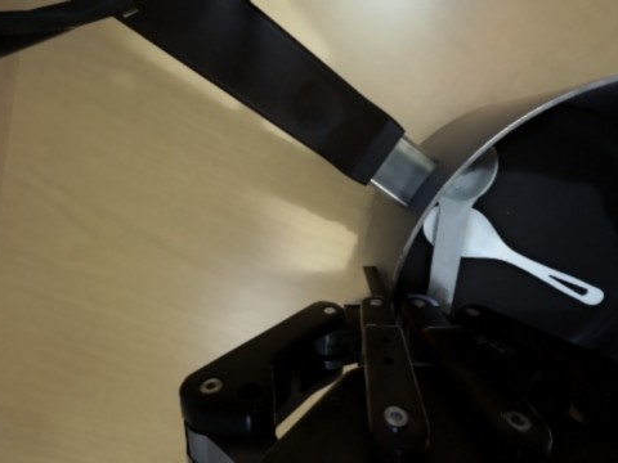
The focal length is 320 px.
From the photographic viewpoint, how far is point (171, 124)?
0.672 feet

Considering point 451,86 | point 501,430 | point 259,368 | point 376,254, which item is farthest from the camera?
point 451,86

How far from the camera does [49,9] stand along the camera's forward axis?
85mm

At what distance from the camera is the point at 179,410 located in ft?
0.879

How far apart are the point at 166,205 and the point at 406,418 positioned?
199mm

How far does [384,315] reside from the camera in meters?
0.110

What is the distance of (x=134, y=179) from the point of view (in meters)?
0.216

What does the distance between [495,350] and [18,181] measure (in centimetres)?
28.3

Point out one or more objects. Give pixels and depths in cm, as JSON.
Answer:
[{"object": "white spoon", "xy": [479, 232], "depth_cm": 20.8}]

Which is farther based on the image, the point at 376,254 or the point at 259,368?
the point at 376,254

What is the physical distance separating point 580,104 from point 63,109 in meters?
0.302

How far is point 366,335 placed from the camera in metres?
0.094

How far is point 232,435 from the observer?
76 mm

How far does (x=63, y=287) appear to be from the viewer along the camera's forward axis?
0.240 m

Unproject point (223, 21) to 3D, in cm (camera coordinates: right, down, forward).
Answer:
(-2.7, -6.9, 10.8)

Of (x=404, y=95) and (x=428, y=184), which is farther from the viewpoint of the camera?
(x=404, y=95)

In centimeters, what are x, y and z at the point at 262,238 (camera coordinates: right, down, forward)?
(-3.1, 0.5, 22.3)

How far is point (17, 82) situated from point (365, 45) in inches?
8.05
